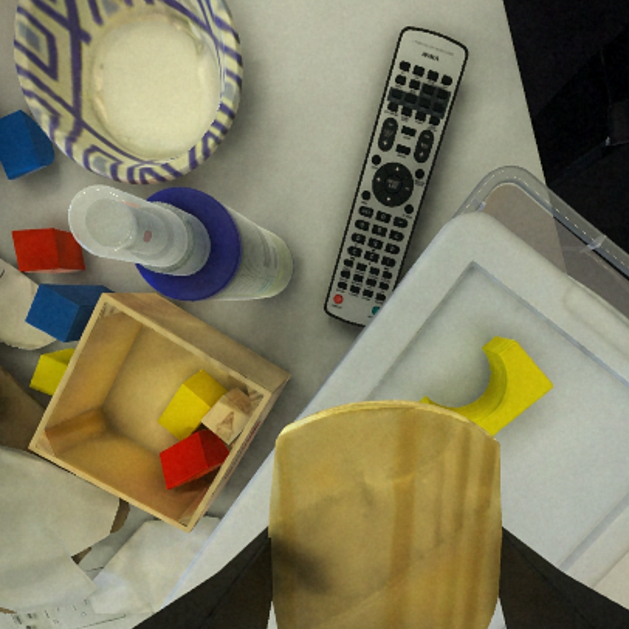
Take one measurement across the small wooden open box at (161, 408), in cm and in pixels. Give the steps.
Real size: about 13.5 cm
Opposite edges: (70, 359), (244, 453)
Apparent size = sqrt((244 - 70)^2 + (453 - 359)^2) = 198 px
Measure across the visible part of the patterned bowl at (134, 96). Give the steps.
Real size: about 14.8 cm
Opposite edges: (18, 75), (242, 75)
Apparent size = 242 - 18 = 224 px
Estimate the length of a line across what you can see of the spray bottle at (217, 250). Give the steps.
Real size: about 4.4 cm
Opposite edges: (209, 300), (225, 204)
Apparent size = sqrt((225 - 209)^2 + (300 - 204)^2) = 97 px
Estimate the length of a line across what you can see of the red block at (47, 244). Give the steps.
Real size: about 3.2 cm
Opposite edges: (46, 228), (49, 272)
Apparent size = sqrt((49 - 46)^2 + (272 - 228)^2) = 44 px
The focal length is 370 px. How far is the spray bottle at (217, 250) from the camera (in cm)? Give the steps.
Distance from the camera = focal length * real size / apparent size = 370 * 4.4 / 97 = 16.8 cm
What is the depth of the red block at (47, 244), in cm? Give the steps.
Distance from the camera = focal length * real size / apparent size = 370 * 3.2 / 44 = 26.9 cm
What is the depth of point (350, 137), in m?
0.287
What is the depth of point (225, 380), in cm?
32.1
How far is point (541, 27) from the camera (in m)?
0.921
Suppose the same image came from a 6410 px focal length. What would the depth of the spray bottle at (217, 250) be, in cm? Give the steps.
Distance from the camera = focal length * real size / apparent size = 6410 * 4.4 / 97 = 290.8 cm
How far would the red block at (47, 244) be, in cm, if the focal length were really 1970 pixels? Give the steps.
Distance from the camera = focal length * real size / apparent size = 1970 * 3.2 / 44 = 143.3 cm
